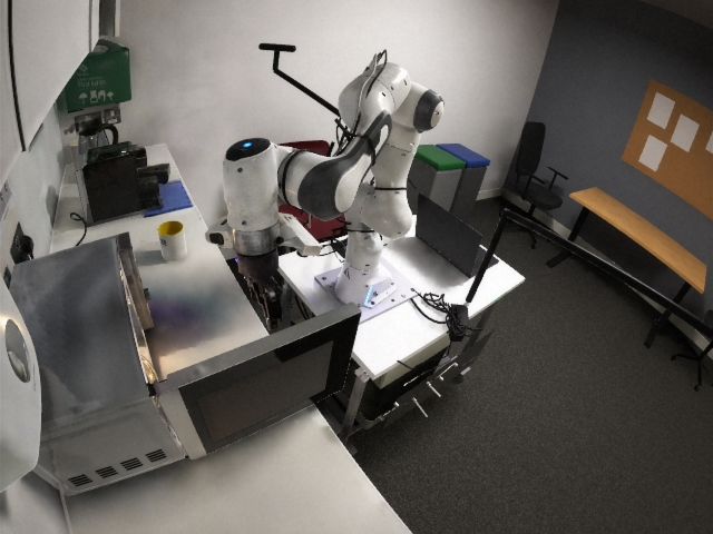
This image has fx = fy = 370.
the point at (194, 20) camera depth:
1.42 m
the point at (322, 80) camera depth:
2.07 m
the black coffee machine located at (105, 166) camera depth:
1.00 m
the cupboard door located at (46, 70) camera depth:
0.15 m
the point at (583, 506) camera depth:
1.33 m
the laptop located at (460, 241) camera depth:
1.36 m
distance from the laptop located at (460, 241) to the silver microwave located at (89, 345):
1.24 m
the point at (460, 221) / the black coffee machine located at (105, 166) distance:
1.28 m
